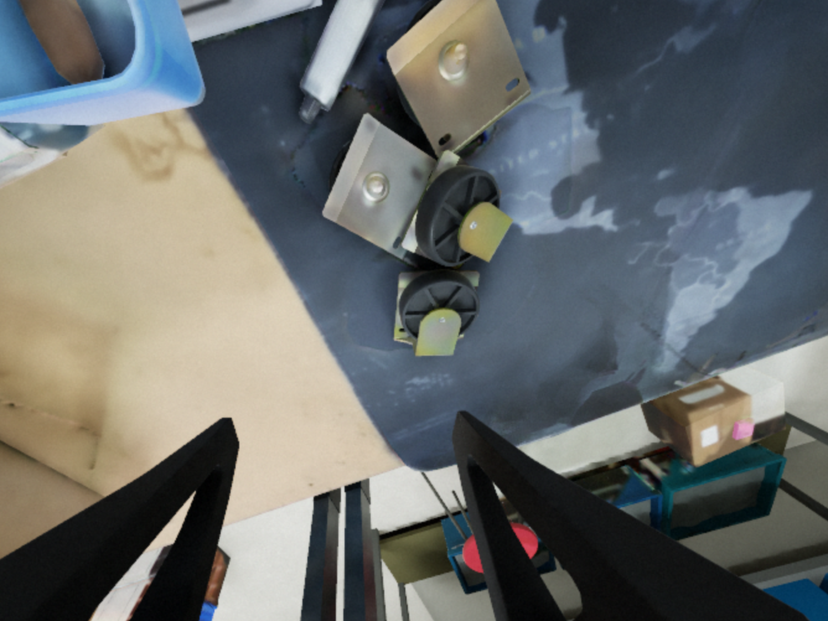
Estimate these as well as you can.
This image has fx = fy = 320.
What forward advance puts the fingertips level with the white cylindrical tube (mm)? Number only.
120

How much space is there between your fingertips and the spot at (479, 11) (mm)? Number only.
187

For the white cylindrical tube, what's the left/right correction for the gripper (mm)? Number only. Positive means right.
6

